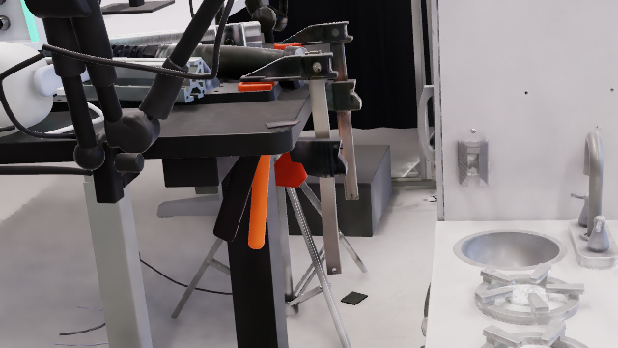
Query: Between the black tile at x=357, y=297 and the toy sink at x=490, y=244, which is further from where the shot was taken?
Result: The black tile
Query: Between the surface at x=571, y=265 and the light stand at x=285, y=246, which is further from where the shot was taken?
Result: The light stand at x=285, y=246
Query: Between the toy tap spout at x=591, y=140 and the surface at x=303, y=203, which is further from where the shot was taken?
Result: The surface at x=303, y=203
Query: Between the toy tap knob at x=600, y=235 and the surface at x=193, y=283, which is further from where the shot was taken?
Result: The surface at x=193, y=283
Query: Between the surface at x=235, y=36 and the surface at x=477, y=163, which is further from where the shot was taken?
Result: The surface at x=477, y=163
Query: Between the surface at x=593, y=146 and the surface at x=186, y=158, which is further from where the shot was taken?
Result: The surface at x=593, y=146
